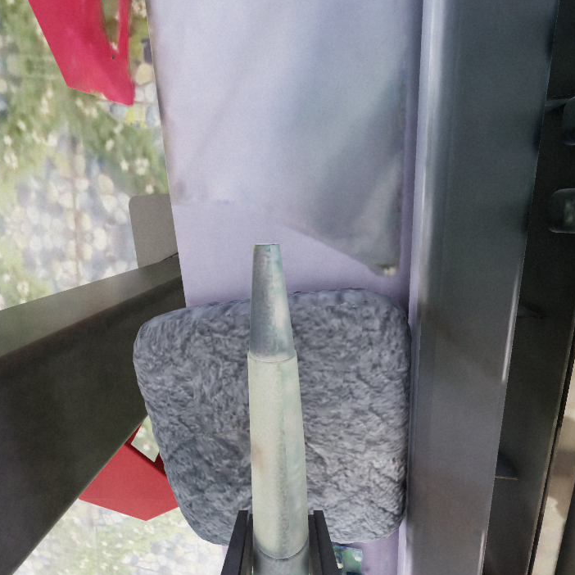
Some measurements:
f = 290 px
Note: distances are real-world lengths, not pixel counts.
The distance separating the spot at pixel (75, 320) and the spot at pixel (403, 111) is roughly 0.325 m.
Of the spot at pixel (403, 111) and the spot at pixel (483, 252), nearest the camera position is the spot at pixel (483, 252).
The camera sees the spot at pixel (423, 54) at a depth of 0.130 m.
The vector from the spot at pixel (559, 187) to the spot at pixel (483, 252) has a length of 0.042 m.
